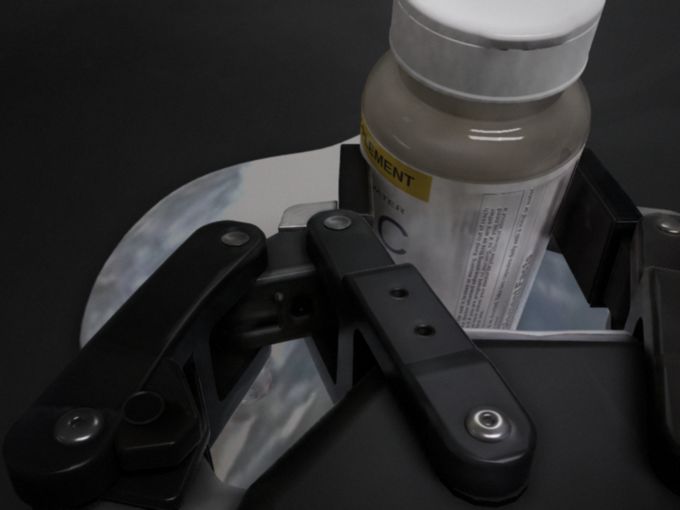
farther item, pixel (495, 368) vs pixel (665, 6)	pixel (665, 6)
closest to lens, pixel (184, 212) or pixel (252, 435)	pixel (252, 435)
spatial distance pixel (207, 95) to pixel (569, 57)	23.8 centimeters
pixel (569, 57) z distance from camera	12.4 centimeters
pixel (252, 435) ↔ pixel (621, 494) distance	13.3 centimeters
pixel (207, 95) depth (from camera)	33.2 centimeters
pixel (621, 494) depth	7.7 centimeters
